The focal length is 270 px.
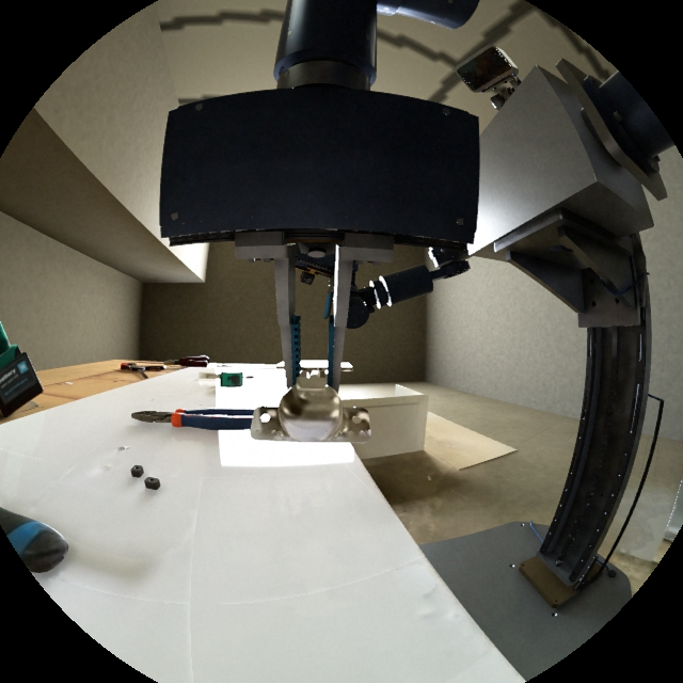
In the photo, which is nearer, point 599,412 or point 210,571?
point 210,571

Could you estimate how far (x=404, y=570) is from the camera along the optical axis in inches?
4.16

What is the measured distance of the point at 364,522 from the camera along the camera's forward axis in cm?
15.5

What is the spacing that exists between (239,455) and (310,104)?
301 millimetres

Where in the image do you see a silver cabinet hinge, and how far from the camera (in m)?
(326, 417), 0.128 m

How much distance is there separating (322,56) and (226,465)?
1.051ft

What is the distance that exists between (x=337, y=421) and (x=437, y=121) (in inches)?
6.20

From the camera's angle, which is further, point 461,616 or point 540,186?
point 540,186

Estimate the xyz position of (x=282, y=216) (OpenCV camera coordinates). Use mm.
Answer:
(-26, -56, 108)

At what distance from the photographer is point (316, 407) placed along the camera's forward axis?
0.13 m

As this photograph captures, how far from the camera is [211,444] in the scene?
0.895ft

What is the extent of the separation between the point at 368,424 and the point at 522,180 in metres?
0.36

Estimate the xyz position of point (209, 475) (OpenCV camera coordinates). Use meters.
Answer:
(-0.120, 0.122, 0.202)

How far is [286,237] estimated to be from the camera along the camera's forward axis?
0.390ft

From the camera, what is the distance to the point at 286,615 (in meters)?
0.07

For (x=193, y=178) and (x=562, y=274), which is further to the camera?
(x=562, y=274)

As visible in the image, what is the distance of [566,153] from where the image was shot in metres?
0.16

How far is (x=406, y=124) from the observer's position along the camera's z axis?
93 mm
